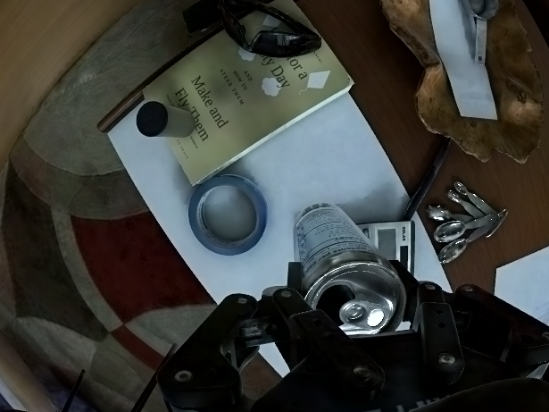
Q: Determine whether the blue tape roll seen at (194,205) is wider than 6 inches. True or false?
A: False.
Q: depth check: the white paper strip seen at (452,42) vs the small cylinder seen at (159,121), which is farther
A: The white paper strip.
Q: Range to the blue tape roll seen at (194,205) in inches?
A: 12.5 inches.
